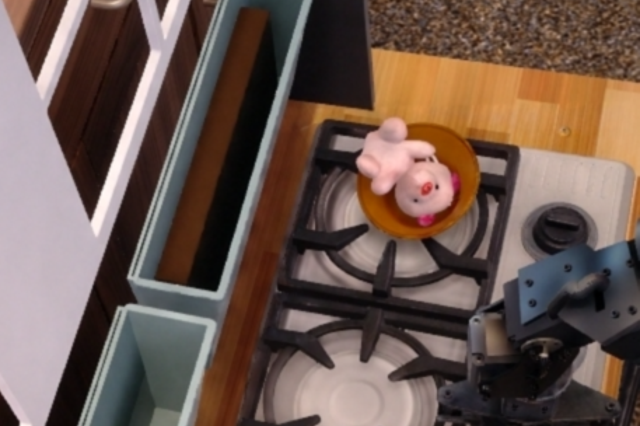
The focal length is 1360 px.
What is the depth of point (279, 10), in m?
0.885
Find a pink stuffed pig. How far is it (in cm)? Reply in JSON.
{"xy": [397, 164], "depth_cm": 87.5}
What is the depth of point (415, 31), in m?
1.663
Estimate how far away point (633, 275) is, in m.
0.614
